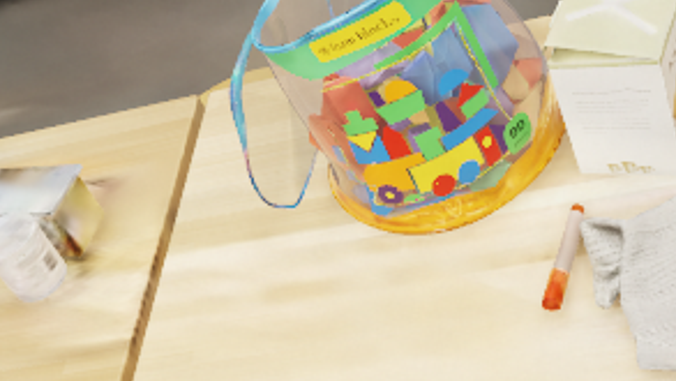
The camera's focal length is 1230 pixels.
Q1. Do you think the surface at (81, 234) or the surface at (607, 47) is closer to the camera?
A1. surface at (607, 47)

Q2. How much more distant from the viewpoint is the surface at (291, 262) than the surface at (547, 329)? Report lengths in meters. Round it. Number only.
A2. 0.2

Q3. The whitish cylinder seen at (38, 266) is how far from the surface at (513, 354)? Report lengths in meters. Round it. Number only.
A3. 0.6

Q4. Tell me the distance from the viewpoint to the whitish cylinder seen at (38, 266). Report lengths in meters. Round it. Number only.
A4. 1.5

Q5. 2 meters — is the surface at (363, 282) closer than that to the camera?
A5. yes

